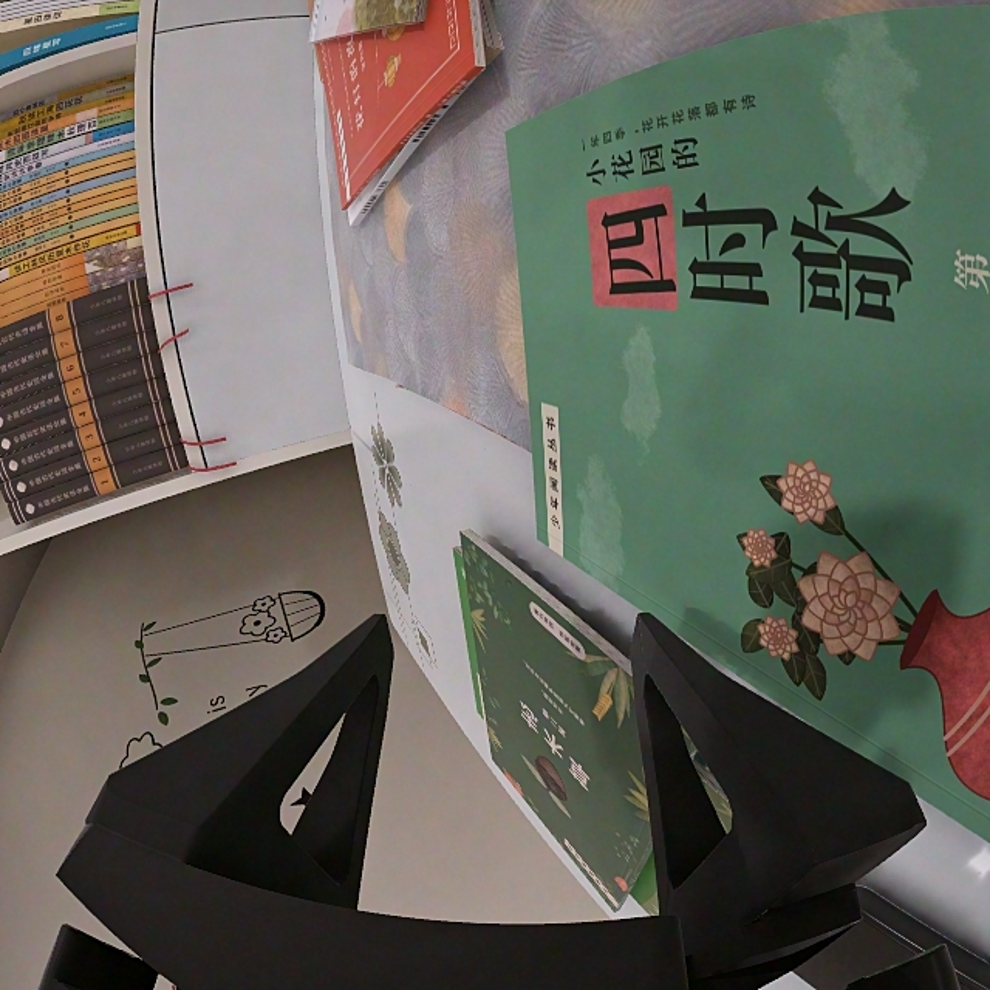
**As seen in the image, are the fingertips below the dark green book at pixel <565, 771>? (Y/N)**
N.

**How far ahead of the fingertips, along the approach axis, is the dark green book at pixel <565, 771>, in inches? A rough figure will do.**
2 in.

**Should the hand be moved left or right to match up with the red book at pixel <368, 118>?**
Left.

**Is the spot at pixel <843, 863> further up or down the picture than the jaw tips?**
Down.

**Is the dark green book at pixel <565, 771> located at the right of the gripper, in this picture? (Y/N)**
Y.

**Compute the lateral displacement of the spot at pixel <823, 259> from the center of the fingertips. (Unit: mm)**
62 mm to the right.

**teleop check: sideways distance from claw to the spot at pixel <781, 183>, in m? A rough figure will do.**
0.06 m to the right.

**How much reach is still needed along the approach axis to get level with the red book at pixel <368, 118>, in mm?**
221 mm.

